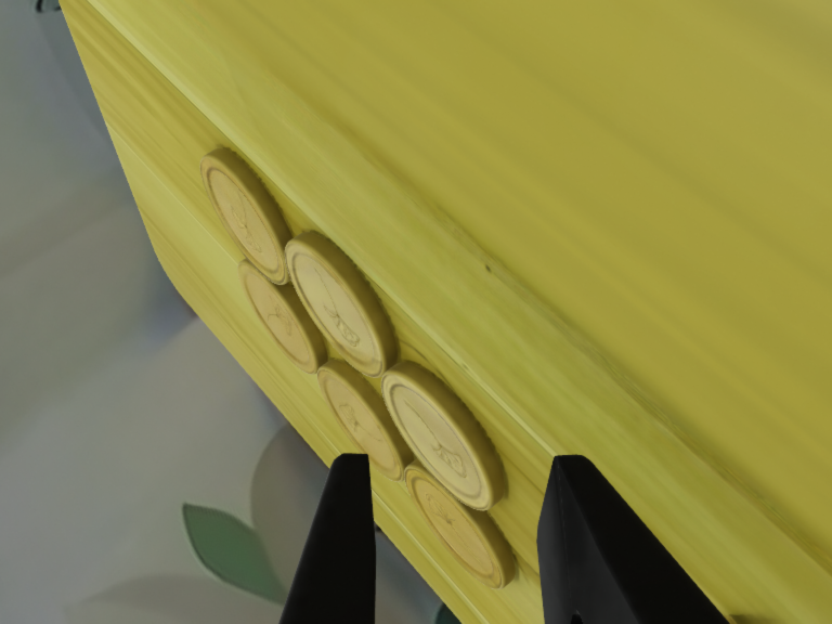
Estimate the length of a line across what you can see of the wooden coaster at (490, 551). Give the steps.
Actual size ≈ 7.8 cm
Opposite edges: (405, 470), (513, 578)
Size in pixels = √((513 - 405)² + (578 - 470)²) = 153 px
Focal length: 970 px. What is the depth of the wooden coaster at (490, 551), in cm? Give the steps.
Depth = focal length · actual size / size in pixels = 970 · 7.8 / 153 = 49.5 cm
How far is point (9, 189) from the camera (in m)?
0.740
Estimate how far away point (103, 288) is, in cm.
84.2
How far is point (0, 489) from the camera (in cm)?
76.1
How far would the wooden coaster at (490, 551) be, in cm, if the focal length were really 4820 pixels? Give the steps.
Depth = focal length · actual size / size in pixels = 4820 · 7.8 / 153 = 245.7 cm
